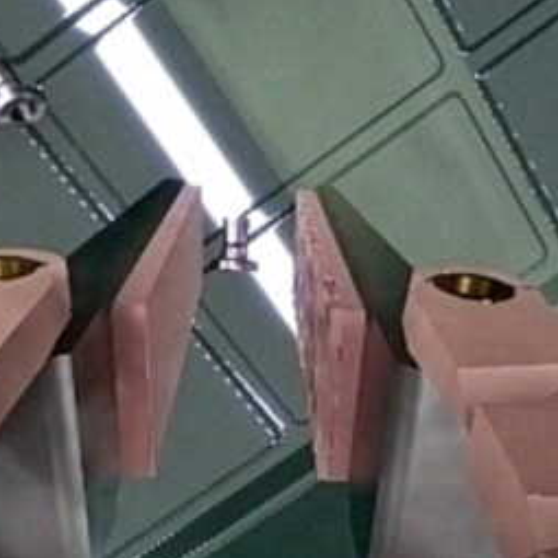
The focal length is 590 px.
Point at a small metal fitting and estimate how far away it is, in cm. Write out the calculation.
Position in the image: (239, 252)
Opposite edges: (234, 216), (234, 271)
Apparent size = 271 - 216 = 55 px
Real size ~ 1.1 cm
Depth = focal length * real size / apparent size = 590 * 1.1 / 55 = 11.8 cm
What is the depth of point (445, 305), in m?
0.040
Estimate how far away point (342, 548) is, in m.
0.147
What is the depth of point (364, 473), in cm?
5.2
